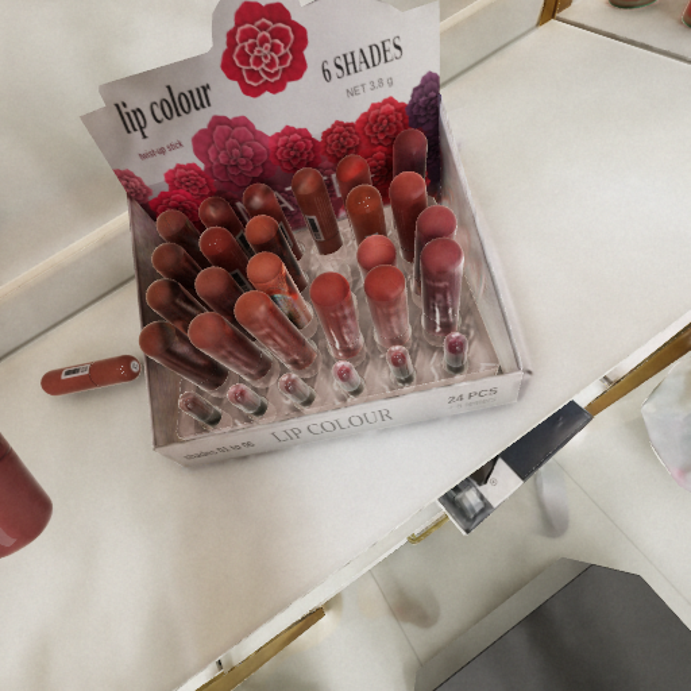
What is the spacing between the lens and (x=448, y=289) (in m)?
0.187

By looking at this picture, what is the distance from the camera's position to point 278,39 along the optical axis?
19.6 centimetres

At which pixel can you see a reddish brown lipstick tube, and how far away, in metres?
(132, 367), 0.274 metres

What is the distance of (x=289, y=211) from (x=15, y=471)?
22.3cm

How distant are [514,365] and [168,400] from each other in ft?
0.703

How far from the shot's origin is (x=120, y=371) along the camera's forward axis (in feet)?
0.876

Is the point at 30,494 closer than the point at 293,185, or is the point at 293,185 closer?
the point at 30,494

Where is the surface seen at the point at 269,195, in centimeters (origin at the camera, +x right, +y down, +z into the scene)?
(-4.9, -9.7, 22.8)

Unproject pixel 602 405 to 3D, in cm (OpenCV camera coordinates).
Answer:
(48.0, 11.2, 66.3)

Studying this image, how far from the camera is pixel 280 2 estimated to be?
18.8 centimetres

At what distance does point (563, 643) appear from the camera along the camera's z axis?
721 millimetres

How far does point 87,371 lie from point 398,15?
0.311 m

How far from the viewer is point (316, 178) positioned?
0.223m

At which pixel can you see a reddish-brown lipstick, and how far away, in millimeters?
(285, 348), 211 millimeters

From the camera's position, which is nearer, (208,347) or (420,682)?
(208,347)

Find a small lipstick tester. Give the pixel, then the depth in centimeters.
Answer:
(394,356), 18.7 centimeters

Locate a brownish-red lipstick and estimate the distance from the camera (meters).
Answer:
(230, 339), 0.194 meters

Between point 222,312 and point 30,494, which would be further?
point 222,312

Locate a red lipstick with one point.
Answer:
(396,324)

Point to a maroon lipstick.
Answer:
[446, 297]

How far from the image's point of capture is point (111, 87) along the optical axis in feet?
0.675

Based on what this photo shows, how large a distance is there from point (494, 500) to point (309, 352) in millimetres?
467

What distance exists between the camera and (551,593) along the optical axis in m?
0.775
